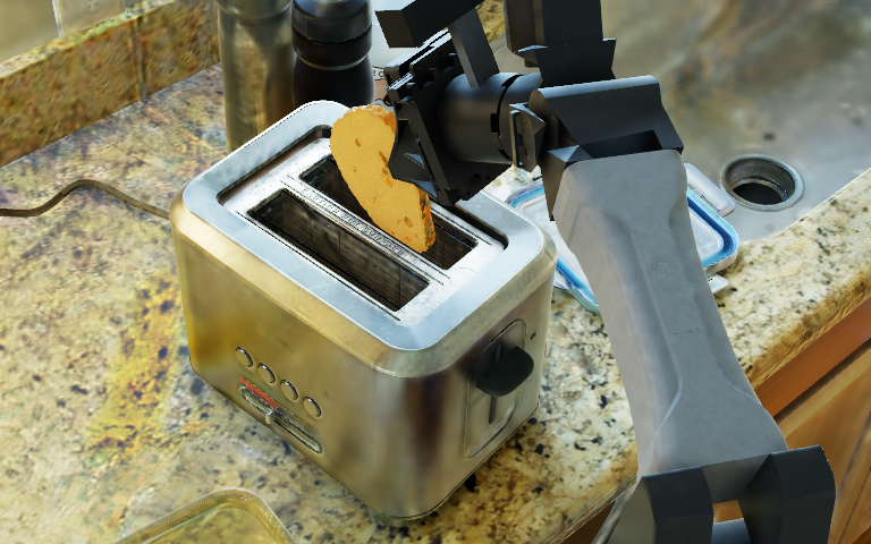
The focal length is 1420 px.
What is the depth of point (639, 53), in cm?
177.7
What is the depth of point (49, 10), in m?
1.313
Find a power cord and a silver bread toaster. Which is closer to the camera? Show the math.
Power cord: at (129, 202), depth: about 131.6 cm
Silver bread toaster: at (391, 360), depth: about 94.9 cm
Depths: 94.9 < 131.6
Answer: silver bread toaster
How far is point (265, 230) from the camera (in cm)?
103.7
